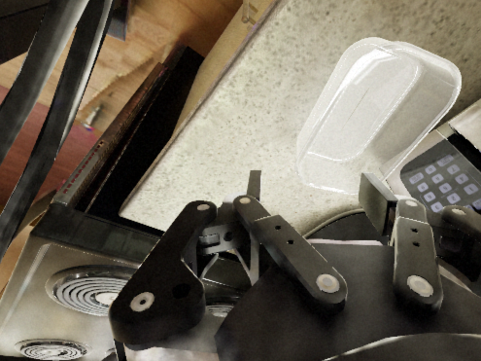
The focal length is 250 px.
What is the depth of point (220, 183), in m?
0.409
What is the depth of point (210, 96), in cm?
31.2
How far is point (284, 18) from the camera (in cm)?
26.2
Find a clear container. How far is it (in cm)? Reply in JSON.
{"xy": [378, 128], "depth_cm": 36.0}
